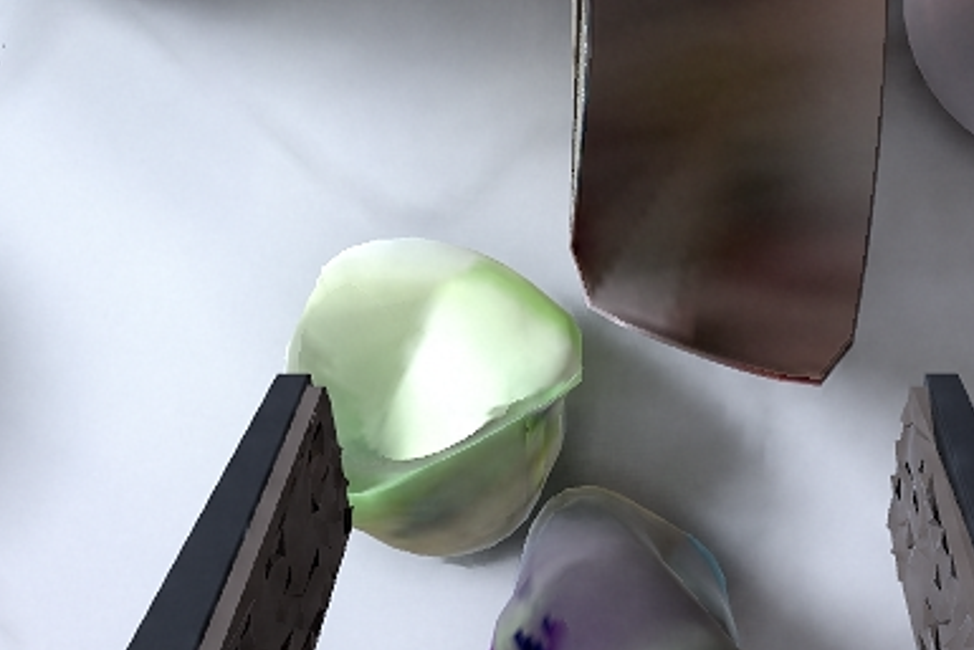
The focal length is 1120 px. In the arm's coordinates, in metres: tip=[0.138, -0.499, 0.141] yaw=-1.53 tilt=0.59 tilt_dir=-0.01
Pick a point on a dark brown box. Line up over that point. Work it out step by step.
Dark brown box: at (686, 221)
Going straight down, the gripper lands at: (617, 368)
Gap right in the picture ≈ 0.010 m
Gap up in the picture ≈ 0.032 m
Picture right, in the arm's axes = (cos(yaw), sin(yaw)) = (cos(-1.53), sin(-1.53)) = (0.041, -0.999)
Picture up, in the arm's axes = (-sin(yaw), cos(yaw)) = (0.999, 0.041)
Move = gap right × picture right + gap up × picture up = 0.010 × (0.041, -0.999) + 0.032 × (0.999, 0.041) = (0.032, -0.009) m
Target = tip + move = (0.138, -0.499) + (0.032, -0.009) = (0.170, -0.508) m
Distance to move = √(0.032² + (-0.009)²) = 0.033 m
Lined up to begin with (within 0.02 m)? 0.033 ≥ 0.02, so no
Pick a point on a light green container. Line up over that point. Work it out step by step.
Light green container: at (459, 476)
Going straight down, the gripper lands at: (617, 368)
Gap right in the picture ≈ -0.035 m
Gap up in the picture ≈ -0.022 m
Picture right, in the arm's axes = (cos(yaw), sin(yaw)) = (cos(-1.53), sin(-1.53)) = (0.041, -0.999)
Picture up, in the arm's axes = (-sin(yaw), cos(yaw)) = (0.999, 0.041)
Move = gap right × picture right + gap up × picture up = -0.035 × (0.041, -0.999) + (-0.022) × (0.999, 0.041) = (-0.023, 0.034) m
Target = tip + move = (0.138, -0.499) + (-0.023, 0.034) = (0.115, -0.465) m
Distance to move = √((-0.023)² + 0.034²) = 0.041 m
Lined up to begin with (within 0.02 m)? 0.041 ≥ 0.02, so no
